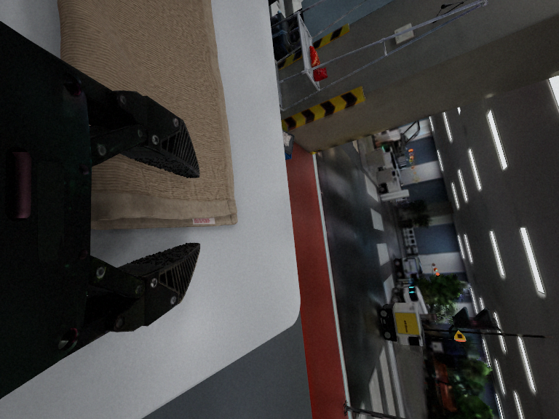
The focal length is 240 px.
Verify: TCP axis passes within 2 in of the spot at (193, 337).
nope

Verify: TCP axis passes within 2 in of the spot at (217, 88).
nope

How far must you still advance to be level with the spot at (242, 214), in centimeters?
Still 11 cm.

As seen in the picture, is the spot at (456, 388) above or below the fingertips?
The spot at (456, 388) appears below the fingertips in the picture.

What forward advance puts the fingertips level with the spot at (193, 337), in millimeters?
17 mm ahead.

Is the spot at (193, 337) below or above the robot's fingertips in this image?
The spot at (193, 337) appears below the robot's fingertips in the image.

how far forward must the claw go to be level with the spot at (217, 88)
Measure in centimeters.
I'd say 8 cm.

